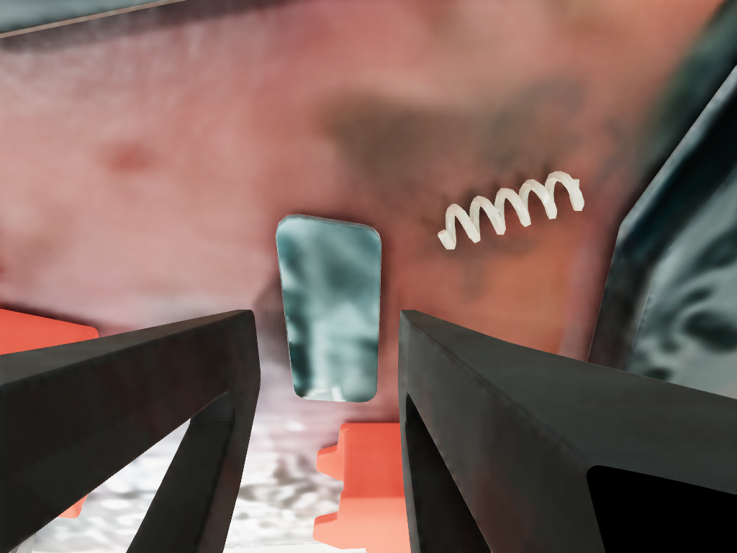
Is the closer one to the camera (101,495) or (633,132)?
(633,132)

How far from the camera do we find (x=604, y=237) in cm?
7.3

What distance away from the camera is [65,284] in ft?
0.23

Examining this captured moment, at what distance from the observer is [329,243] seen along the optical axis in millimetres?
68

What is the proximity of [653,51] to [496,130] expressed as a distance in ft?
0.07

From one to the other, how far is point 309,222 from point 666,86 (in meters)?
0.05

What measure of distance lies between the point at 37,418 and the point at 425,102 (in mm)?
54

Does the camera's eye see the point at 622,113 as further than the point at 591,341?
No

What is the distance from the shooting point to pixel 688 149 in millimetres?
62

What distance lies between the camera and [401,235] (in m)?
0.07

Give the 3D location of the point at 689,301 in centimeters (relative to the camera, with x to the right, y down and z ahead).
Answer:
(4.7, 0.4, 6.5)

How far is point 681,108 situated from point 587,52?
1.7 centimetres

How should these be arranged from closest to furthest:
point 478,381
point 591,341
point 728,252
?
point 478,381 < point 728,252 < point 591,341

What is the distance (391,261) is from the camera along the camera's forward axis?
7.3 centimetres

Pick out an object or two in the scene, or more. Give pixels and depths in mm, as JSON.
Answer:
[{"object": "spring", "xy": [577, 200], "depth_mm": 62}, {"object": "translucent teal plate", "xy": [343, 315], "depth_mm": 75}]

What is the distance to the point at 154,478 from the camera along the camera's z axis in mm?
100

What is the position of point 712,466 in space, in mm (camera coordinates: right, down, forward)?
(11, 6, 15)

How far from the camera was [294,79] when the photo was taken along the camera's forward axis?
0.06 metres
